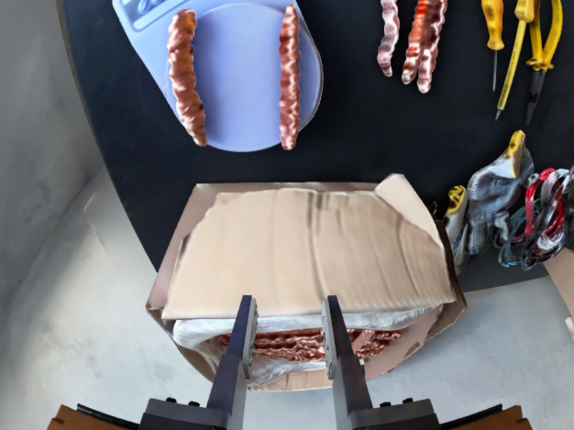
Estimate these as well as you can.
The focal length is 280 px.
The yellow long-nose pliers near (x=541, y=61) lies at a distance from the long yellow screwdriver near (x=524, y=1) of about 3.2 in.
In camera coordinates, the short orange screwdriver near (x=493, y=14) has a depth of 6.5 in.
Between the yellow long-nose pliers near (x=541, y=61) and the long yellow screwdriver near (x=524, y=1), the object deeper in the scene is the yellow long-nose pliers.
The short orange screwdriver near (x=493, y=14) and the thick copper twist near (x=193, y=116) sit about 12.0 in from each other.
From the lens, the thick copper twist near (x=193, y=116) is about 8.4 in away.
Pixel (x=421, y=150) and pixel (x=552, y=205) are 9.2 in apart.
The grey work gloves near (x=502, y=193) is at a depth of 12.7 in.
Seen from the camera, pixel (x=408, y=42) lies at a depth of 8.4 in.
